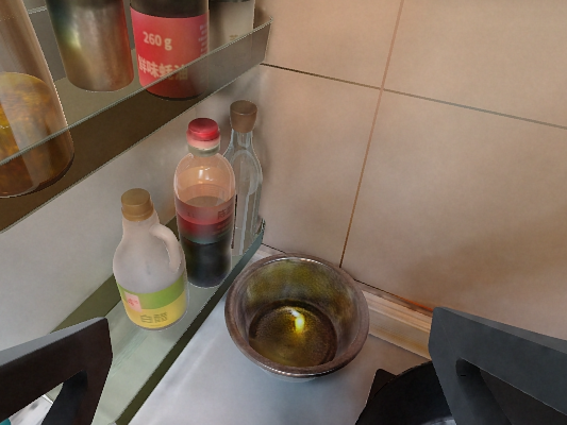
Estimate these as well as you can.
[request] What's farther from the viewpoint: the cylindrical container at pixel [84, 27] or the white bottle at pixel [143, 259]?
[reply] white bottle
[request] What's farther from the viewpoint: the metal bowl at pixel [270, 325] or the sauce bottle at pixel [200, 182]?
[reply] metal bowl
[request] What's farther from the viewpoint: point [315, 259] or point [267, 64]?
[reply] point [315, 259]
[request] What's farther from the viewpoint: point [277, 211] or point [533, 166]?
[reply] point [277, 211]
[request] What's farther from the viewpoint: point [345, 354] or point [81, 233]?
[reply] point [345, 354]
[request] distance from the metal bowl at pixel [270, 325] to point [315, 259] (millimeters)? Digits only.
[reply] 125
